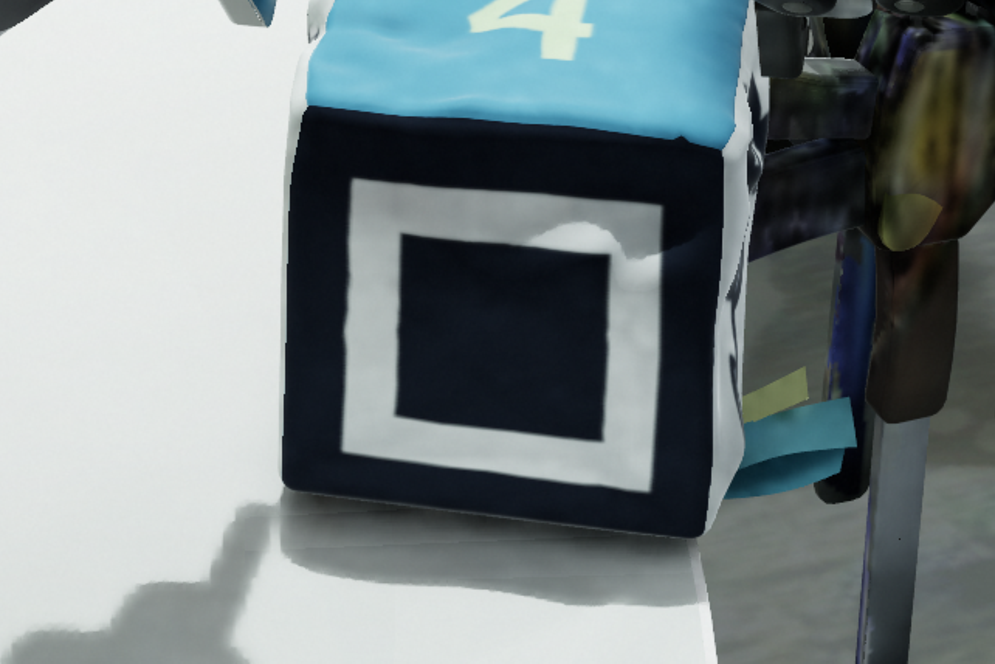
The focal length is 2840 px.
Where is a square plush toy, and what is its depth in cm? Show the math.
Location: (561, 321)
Opposite edges: (282, 228), (749, 236)
Apparent size = sqrt((749 - 282)**2 + (236 - 228)**2) = 467 px
Actual size ~ 8.1 cm
Depth = focal length * actual size / apparent size = 2840 * 8.1 / 467 = 49.3 cm
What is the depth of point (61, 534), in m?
0.503
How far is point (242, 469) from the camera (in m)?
0.524
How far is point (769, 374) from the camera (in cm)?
197.6
